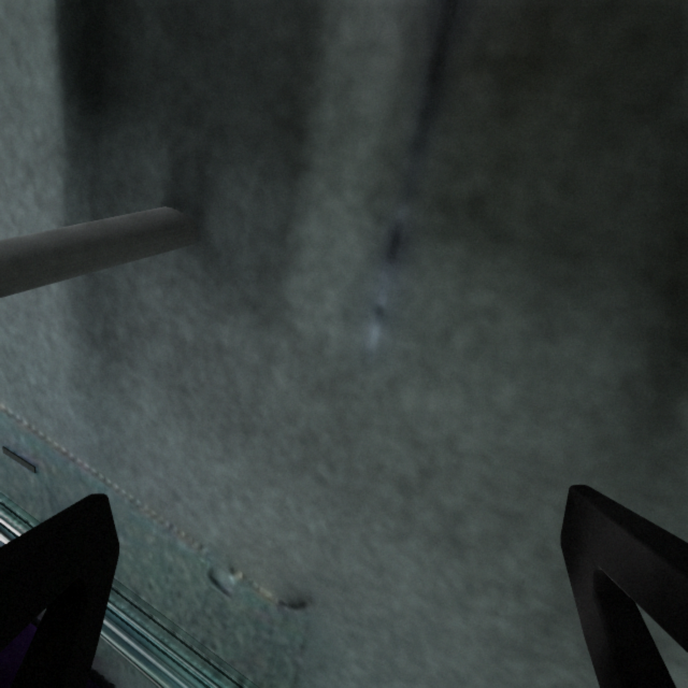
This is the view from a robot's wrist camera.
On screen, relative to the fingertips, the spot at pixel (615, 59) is higher.
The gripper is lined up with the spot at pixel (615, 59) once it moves 19 cm right and 6 cm up.
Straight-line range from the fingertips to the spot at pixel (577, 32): 43 cm.
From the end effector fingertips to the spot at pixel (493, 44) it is 44 cm.
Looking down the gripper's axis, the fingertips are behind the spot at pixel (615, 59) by 38 cm.
